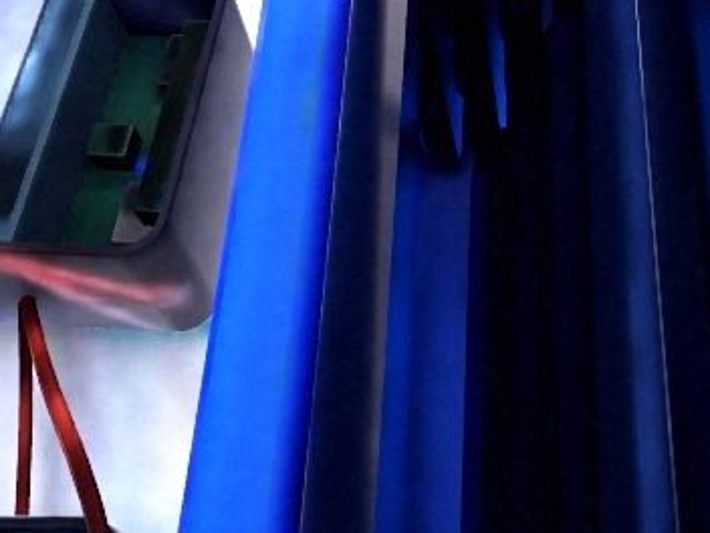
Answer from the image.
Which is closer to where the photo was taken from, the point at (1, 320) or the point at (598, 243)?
That's the point at (598, 243).
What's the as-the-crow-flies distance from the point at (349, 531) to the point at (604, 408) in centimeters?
About 3.2 centimeters apart.
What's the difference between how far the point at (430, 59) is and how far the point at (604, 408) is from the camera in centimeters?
Just about 6.2 centimeters.
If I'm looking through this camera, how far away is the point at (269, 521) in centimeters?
About 8.9 centimeters.
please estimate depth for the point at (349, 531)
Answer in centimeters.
Its depth is about 7.8 centimeters.
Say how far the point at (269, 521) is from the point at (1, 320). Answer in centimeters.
Best guess: 11.1 centimeters.
